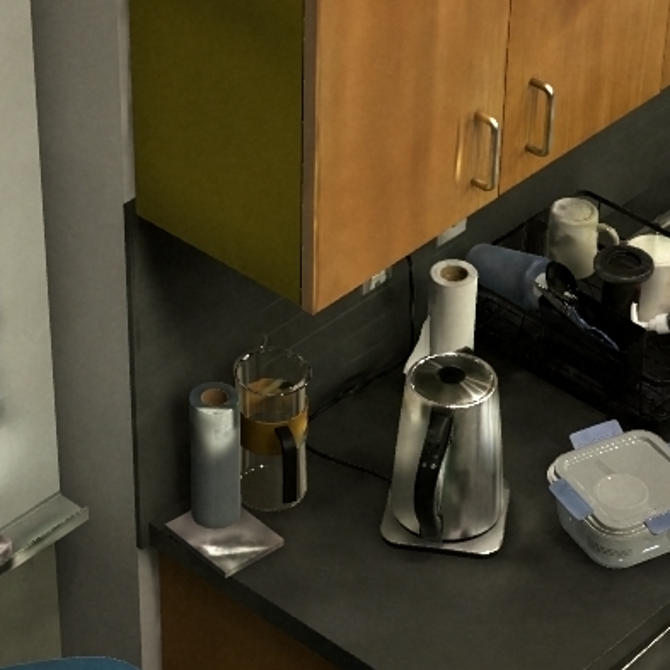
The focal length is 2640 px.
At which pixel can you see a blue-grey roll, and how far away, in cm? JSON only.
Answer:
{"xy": [213, 507], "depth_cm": 353.1}

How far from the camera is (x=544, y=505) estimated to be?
362.5cm

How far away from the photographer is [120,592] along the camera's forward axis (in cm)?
369.3

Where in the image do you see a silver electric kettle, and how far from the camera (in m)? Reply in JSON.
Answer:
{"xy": [464, 406], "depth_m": 3.415}

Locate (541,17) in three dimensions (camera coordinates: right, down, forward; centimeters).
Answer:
(25.2, -38.7, 322.2)

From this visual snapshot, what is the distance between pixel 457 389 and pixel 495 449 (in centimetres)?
10.9

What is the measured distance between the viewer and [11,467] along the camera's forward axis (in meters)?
3.554

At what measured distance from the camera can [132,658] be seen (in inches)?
147.74

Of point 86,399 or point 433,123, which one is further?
point 86,399

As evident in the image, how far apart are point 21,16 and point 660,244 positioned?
111.0cm

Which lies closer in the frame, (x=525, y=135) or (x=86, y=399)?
(x=525, y=135)

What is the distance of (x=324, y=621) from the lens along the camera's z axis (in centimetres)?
343.4

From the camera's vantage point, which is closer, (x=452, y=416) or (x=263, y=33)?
(x=263, y=33)

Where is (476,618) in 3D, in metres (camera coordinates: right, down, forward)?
(0.184, 0.369, 3.444)

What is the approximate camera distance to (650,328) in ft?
12.288

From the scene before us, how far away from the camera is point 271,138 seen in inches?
119.01

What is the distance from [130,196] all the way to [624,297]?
0.857 meters

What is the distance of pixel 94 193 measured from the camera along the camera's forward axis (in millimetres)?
3300

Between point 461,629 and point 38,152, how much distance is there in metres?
0.821
